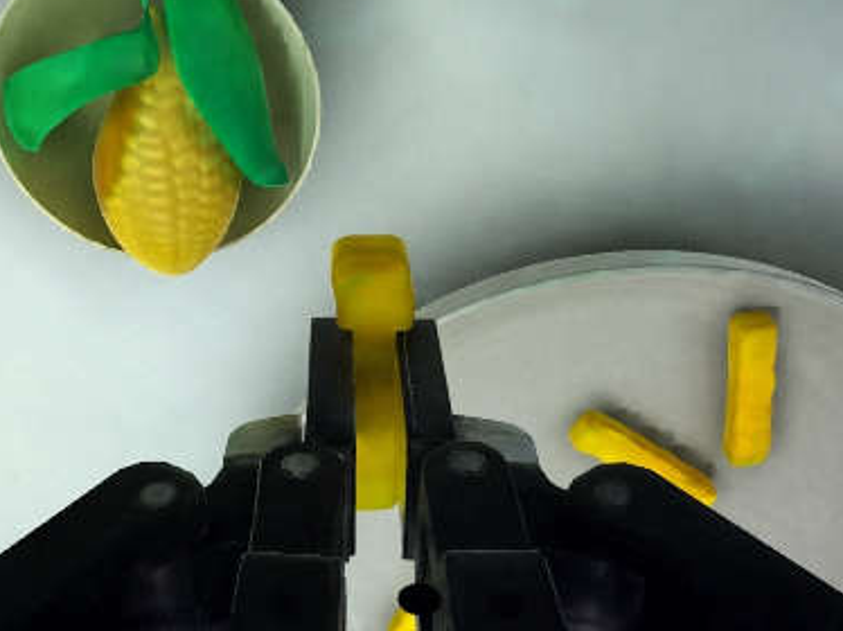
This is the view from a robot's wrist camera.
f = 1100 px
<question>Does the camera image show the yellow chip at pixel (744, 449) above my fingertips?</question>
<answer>no</answer>
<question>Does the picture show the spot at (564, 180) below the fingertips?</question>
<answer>no</answer>
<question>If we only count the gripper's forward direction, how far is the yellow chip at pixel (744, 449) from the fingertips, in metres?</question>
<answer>0.117</answer>
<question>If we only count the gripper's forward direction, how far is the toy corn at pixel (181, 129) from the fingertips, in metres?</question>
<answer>0.083</answer>
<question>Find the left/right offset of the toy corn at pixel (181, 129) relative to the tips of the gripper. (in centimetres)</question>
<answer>left: 4.2</answer>
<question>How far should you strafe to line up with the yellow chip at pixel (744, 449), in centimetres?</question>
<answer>right: 12.2</answer>
